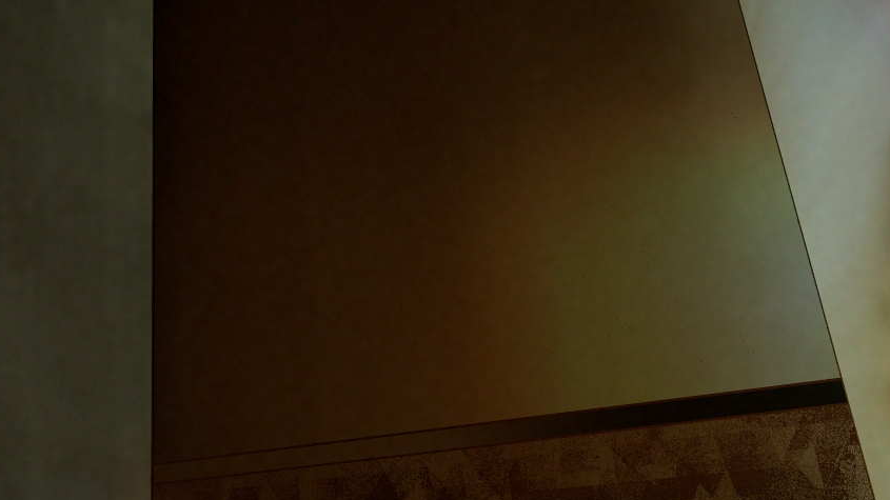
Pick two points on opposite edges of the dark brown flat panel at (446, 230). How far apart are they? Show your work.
True size ≈ 52.6 cm
Endpoints: (155, 231), (800, 229)
Apparent size = √((800 − 155)² + (231 − 229)²) = 645 px
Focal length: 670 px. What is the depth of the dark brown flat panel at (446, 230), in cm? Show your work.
Distance from the camera = focal length × true size ÷ apparent size = 670 × 52.6 ÷ 645 = 54.6 cm
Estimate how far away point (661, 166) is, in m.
0.498
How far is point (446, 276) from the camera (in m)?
0.528
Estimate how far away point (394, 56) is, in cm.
58.9
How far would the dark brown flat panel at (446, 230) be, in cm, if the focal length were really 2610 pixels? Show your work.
Distance from the camera = focal length × true size ÷ apparent size = 2610 × 52.6 ÷ 645 = 212.8 cm
